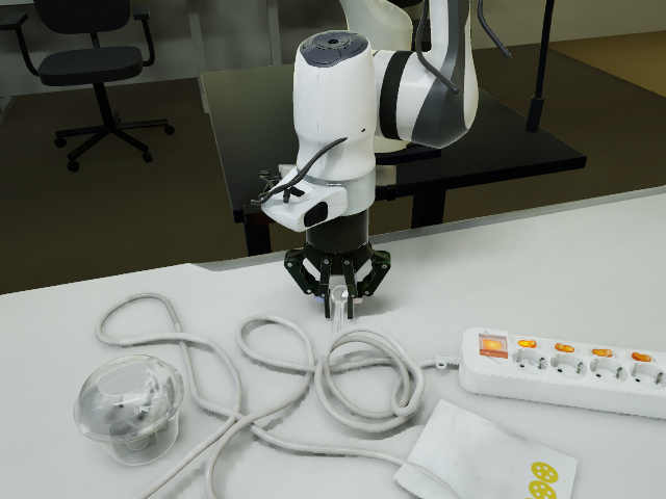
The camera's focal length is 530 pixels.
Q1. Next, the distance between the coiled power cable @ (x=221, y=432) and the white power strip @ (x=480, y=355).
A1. Roughly 29.7 cm in a straight line.

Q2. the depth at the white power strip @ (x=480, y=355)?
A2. 60.7 cm, roughly.

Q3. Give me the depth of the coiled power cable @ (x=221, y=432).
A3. The depth is 53.2 cm.

